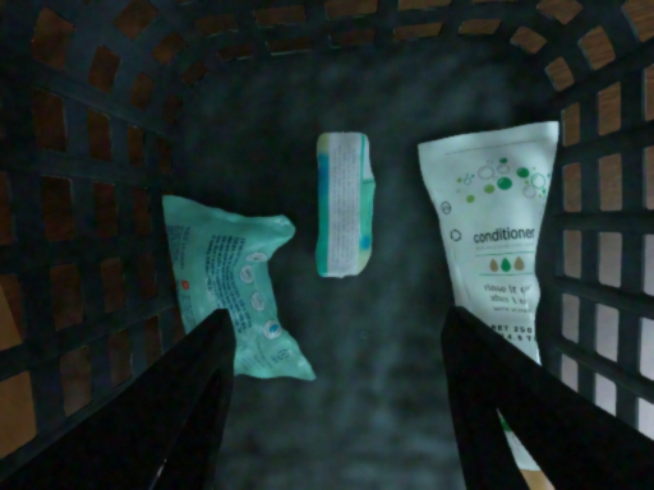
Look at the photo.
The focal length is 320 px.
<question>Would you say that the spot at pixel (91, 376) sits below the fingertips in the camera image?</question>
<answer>Yep.</answer>
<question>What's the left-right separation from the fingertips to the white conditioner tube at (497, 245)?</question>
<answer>About 3.4 inches to the right.</answer>
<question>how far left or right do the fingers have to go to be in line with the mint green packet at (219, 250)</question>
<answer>Roughly 2.3 inches to the left.</answer>
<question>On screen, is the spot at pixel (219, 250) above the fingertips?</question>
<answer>Yep.</answer>
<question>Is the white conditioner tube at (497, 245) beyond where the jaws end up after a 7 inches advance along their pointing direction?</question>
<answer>nope</answer>
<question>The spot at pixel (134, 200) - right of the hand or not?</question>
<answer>nope</answer>
